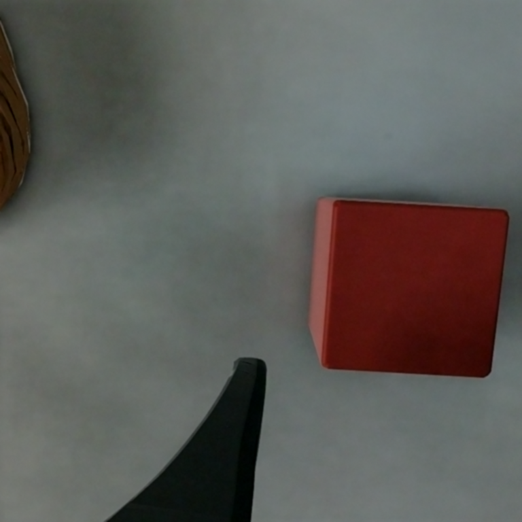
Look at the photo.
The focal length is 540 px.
Q: relative position of the surface at column 69, row 73 wrt fingertips in gripper coords
Spell it out.
A: left by four inches, then up by two inches, then forward by four inches
Q: Which is nearer the gripper, the surface at column 214, row 335 or the red cube?
A: the red cube
Q: in gripper-cam coordinates, is the surface at column 293, row 447 an up move or a down move?
A: down
